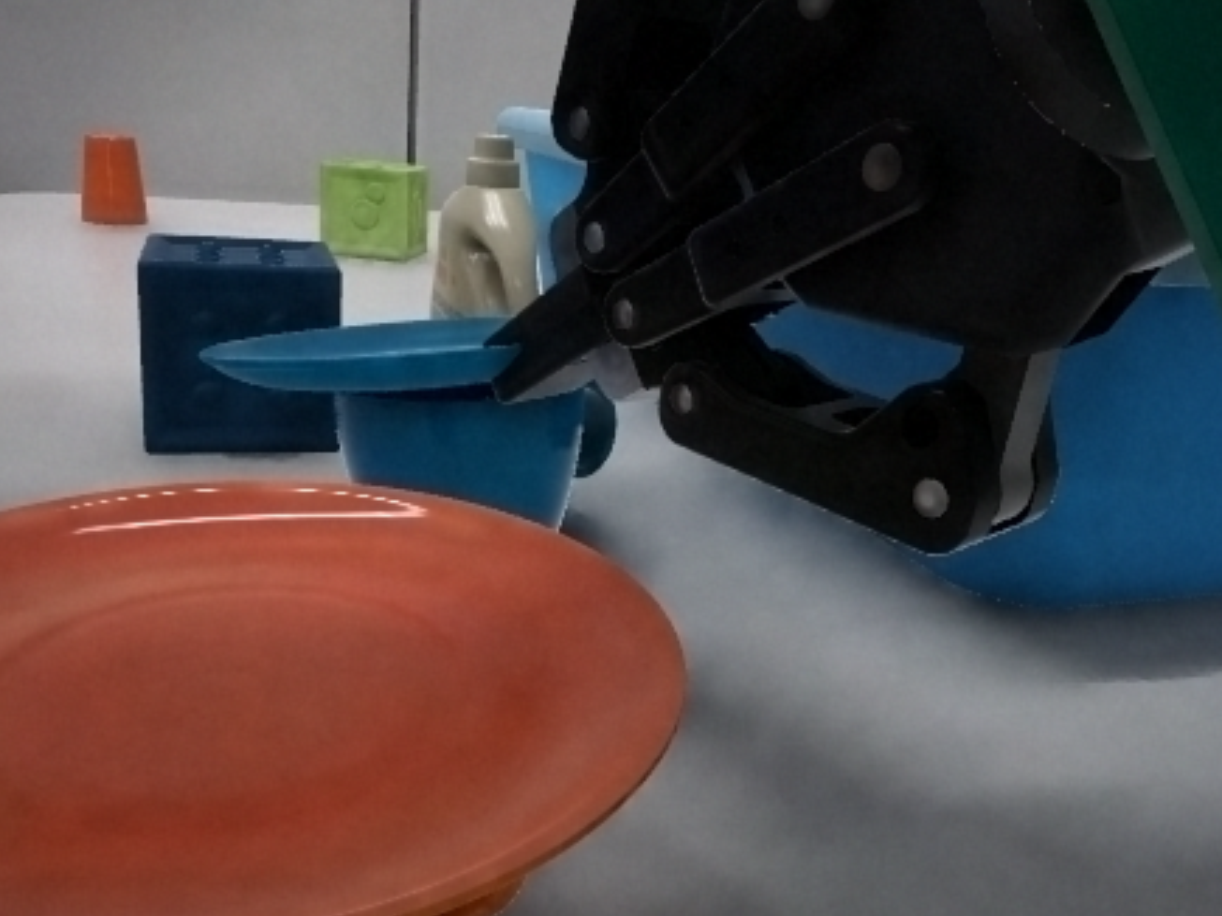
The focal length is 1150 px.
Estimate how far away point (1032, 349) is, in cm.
15.0
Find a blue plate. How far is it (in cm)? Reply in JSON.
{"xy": [397, 363], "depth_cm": 21.5}
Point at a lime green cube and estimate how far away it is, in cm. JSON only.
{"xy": [352, 212], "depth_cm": 68.9}
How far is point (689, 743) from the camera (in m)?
0.207
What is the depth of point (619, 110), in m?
0.190
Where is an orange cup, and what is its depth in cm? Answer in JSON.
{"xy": [119, 200], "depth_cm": 73.6}
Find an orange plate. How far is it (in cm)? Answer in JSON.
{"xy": [21, 664], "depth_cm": 12.5}
